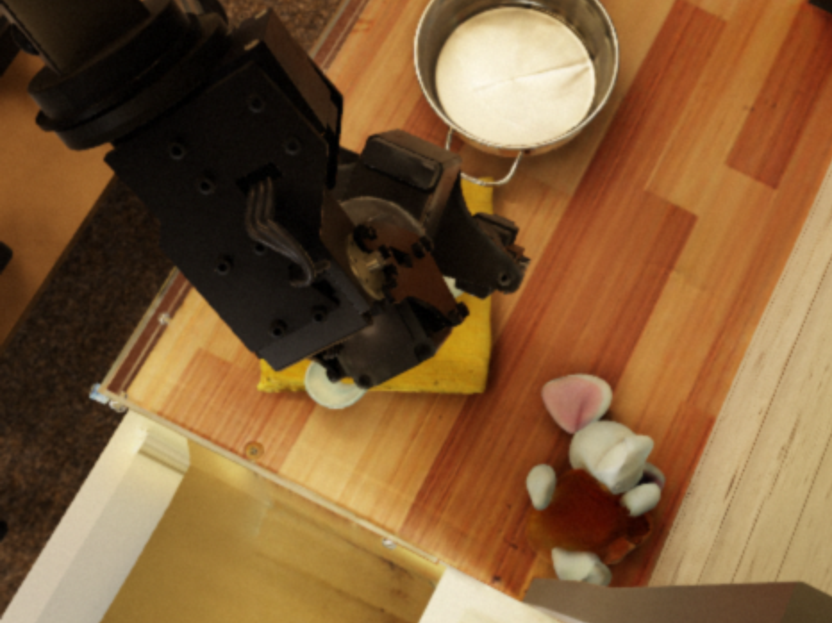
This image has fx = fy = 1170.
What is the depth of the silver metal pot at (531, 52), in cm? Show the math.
Actual size ≈ 9.7 cm
Opposite edges: (429, 103), (610, 17)
Size in the image = √((610 - 429)² + (103 - 17)²) = 200 px
Depth = focal length × actual size / size in the image = 1170 × 9.7 / 200 = 56.7 cm
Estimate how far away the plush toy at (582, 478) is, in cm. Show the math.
Actual size ≈ 5.6 cm
Opposite edges: (532, 469), (660, 492)
Size in the image = √((660 - 532)² + (492 - 469)²) = 130 px
Depth = focal length × actual size / size in the image = 1170 × 5.6 / 130 = 50.4 cm
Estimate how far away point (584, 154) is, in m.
0.569
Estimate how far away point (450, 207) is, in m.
0.430
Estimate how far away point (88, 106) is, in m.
0.269
